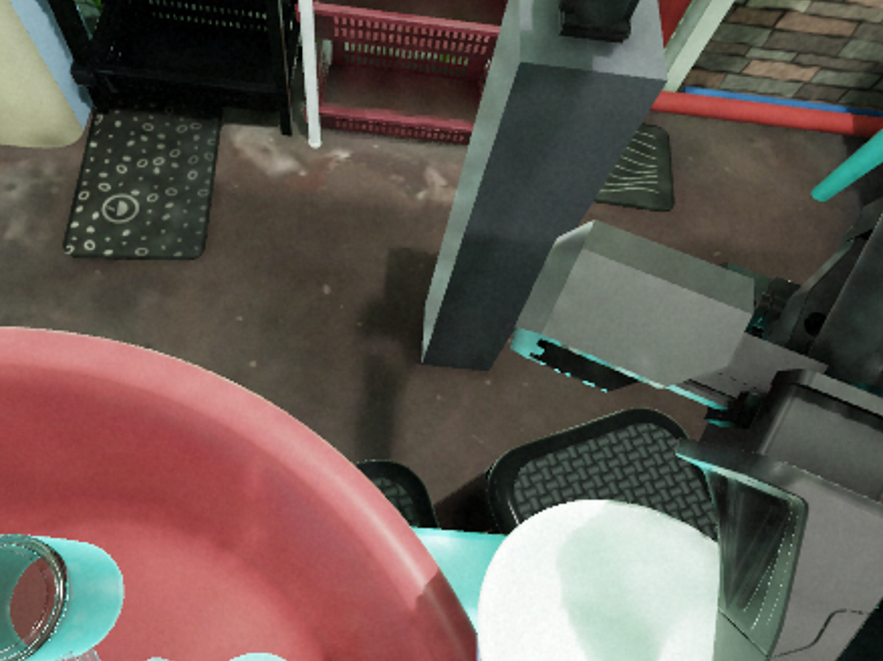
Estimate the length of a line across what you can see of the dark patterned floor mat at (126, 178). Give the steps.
Real span ~ 29.9 cm
Edge pixels: (78, 172), (213, 190)
Apparent span = sqrt((213 - 78)**2 + (190 - 172)**2) = 136 px
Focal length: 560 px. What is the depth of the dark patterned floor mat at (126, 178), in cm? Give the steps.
Distance = focal length * real span / apparent span = 560 * 29.9 / 136 = 123.1 cm
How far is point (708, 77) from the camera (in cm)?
142.4
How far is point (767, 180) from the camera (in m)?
1.386
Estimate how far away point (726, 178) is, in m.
1.379
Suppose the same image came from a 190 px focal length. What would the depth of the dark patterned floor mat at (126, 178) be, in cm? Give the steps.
Distance = focal length * real span / apparent span = 190 * 29.9 / 136 = 41.8 cm
